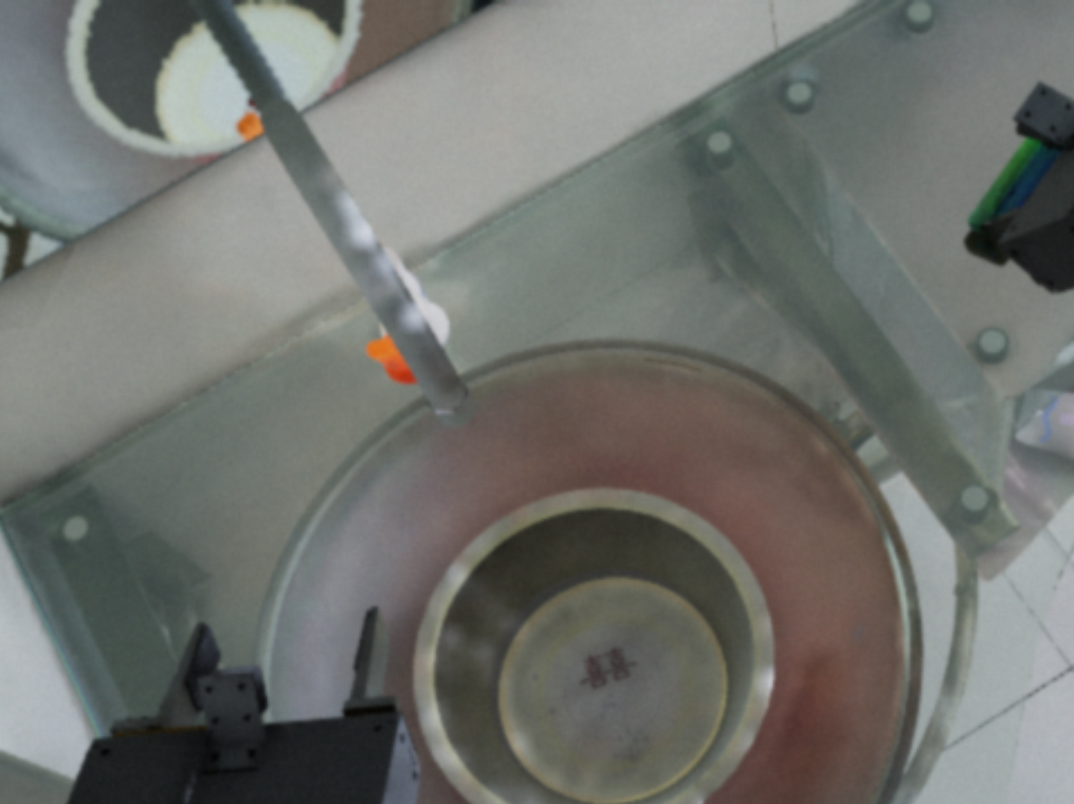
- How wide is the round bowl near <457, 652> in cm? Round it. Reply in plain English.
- The real width of the round bowl near <457, 652> is roughly 23 centimeters.
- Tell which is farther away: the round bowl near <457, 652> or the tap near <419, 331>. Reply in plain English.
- Seen from the camera, of the round bowl near <457, 652> and the tap near <419, 331> the further one is the round bowl.
